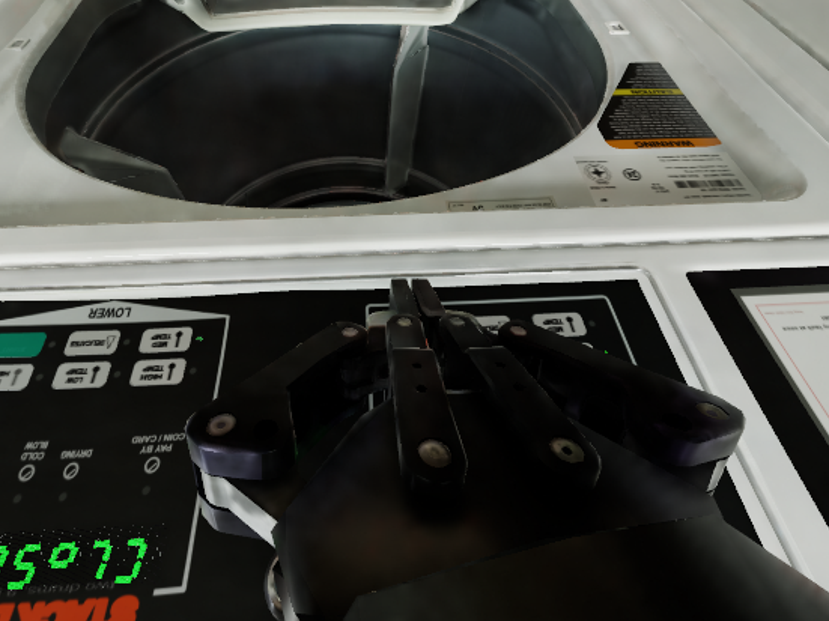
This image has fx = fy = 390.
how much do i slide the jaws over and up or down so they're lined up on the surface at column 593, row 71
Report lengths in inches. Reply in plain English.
You point straight at the surface at column 593, row 71 after moving 8.8 inches right and 4.6 inches up.
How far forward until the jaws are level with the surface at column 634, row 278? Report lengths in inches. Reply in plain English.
Counting only the direction the gripper points, the surface at column 634, row 278 is ahead of the jaw tips by 0.7 inches.
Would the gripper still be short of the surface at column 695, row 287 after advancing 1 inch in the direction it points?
nope
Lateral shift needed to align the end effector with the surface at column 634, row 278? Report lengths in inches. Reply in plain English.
Taken left-right from the claw, the surface at column 634, row 278 is located 4.7 inches right.
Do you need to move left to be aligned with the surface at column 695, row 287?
nope
